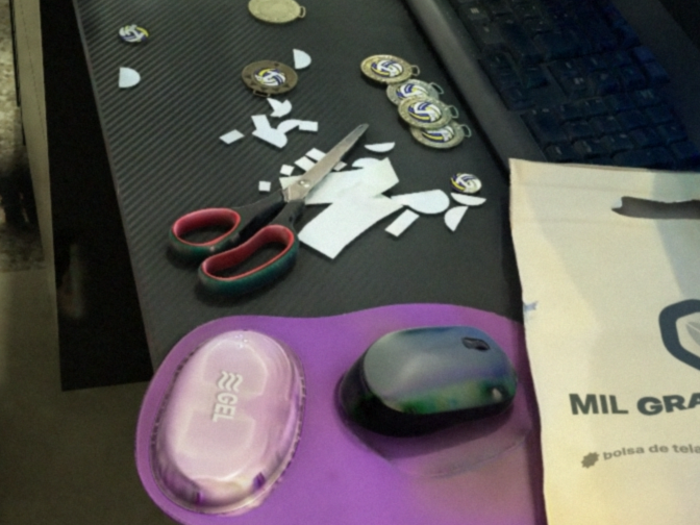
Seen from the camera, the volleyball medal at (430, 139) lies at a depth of 85.7 cm.
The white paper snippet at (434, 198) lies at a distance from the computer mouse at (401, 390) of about 19.0 cm.
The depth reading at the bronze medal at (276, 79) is 88.6 cm.
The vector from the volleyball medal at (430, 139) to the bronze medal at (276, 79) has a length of 11.2 cm.
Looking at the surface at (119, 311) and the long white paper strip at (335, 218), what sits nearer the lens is the long white paper strip at (335, 218).
